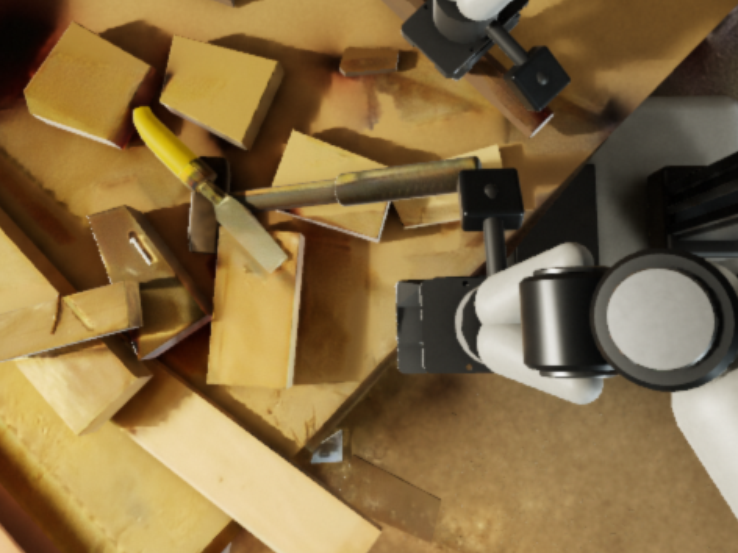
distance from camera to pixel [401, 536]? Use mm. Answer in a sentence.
The range from the camera to pixel [401, 536] is 1474mm.
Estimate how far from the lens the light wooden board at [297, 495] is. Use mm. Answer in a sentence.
The distance between the camera and the light wooden board at [297, 495] comes out to 700mm.
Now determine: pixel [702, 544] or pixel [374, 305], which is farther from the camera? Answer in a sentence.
Of pixel [702, 544] and pixel [374, 305], the camera is farther from pixel [702, 544].
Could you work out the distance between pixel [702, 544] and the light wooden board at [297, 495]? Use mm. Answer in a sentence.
The distance from pixel [702, 544] to the light wooden board at [297, 495] is 1088mm.
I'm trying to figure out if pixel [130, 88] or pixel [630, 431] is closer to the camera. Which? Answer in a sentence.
Measured from the camera, the closer of pixel [130, 88] and pixel [630, 431] is pixel [130, 88].
